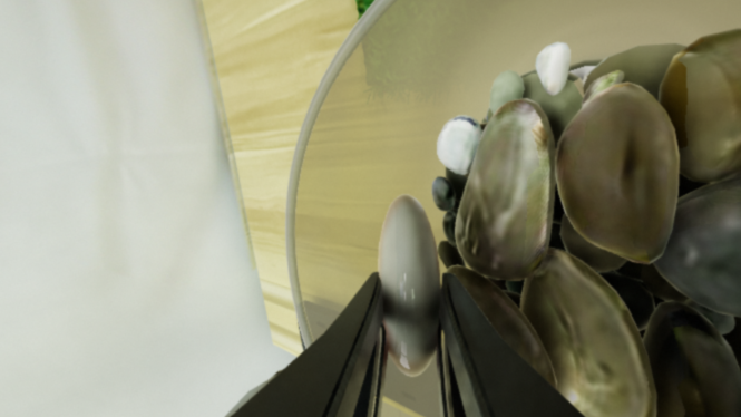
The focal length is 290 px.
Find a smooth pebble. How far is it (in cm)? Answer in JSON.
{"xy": [420, 306], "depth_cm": 7.5}
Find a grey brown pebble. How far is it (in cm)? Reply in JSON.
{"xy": [518, 136], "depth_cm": 9.8}
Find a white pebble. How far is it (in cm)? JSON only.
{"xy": [551, 71], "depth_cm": 10.4}
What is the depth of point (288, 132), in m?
0.325
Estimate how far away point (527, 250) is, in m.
0.107
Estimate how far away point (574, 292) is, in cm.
10.0
